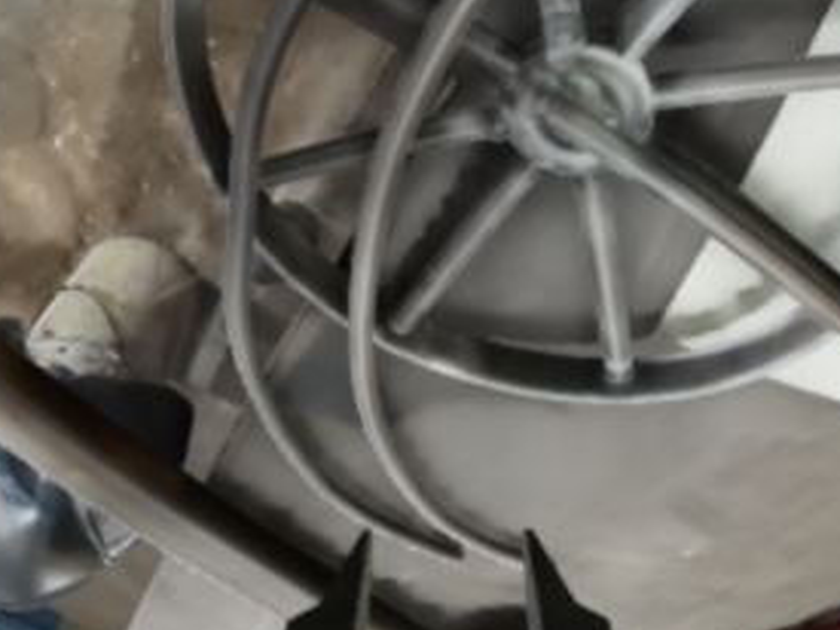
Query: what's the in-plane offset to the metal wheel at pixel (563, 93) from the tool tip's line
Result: 2.0cm to the right, 9.4cm up.
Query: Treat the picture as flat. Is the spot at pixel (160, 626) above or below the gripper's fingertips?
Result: Below.
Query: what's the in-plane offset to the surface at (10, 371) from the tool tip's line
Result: 13.9cm to the left, 1.2cm up.
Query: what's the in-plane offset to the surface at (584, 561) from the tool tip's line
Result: 5.4cm to the right, 8.7cm down.
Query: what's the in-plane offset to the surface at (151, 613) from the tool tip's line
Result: 16.2cm to the left, 17.8cm down.
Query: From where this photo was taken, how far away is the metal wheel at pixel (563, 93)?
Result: 11.9cm.
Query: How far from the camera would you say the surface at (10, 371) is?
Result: 20.4cm.
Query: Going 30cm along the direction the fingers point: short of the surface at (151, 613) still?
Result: No.
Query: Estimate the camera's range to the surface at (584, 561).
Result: 27.7cm.
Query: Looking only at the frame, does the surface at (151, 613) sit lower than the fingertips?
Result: Yes.
